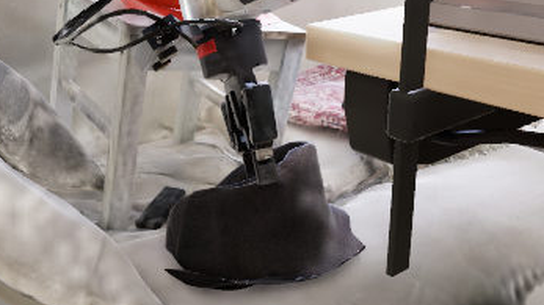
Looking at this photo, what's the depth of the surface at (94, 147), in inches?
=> roughly 48.7 in
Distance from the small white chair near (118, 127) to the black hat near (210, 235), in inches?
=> roughly 8.3 in
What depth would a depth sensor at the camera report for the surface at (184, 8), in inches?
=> roughly 29.9 in
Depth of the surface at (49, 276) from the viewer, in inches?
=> roughly 25.1 in
